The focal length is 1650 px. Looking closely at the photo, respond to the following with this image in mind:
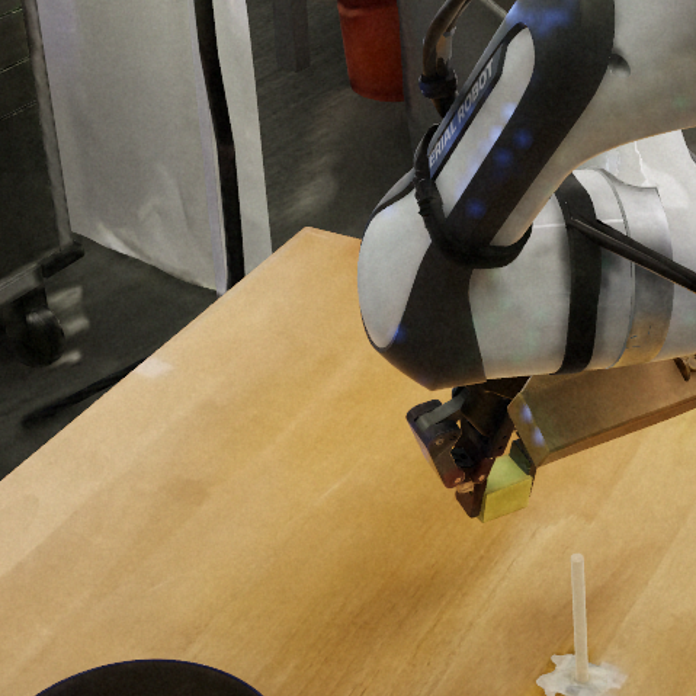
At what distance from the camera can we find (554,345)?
29.61 inches

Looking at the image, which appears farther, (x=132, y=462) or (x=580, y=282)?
(x=132, y=462)

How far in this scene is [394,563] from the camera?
1.101 metres

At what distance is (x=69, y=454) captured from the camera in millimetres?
1219

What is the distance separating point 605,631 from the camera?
103.7 centimetres

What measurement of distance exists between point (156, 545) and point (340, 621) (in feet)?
0.491

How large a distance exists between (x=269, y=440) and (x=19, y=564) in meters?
0.209

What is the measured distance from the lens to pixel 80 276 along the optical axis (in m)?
2.935

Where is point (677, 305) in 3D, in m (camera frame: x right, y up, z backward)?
(0.151, 0.019, -0.755)

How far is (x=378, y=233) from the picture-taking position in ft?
2.476

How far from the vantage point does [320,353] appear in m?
1.318

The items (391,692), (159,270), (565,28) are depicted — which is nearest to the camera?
(565,28)

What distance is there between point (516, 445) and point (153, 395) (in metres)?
0.354

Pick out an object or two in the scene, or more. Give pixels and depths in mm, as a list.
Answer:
- yellow block (497,502): 1028 mm

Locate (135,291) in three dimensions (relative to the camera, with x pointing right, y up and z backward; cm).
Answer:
(-37.0, 9.9, -288.4)

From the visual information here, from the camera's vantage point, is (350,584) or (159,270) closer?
(350,584)

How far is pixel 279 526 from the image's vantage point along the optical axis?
3.735 feet

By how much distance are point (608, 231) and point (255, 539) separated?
469 mm
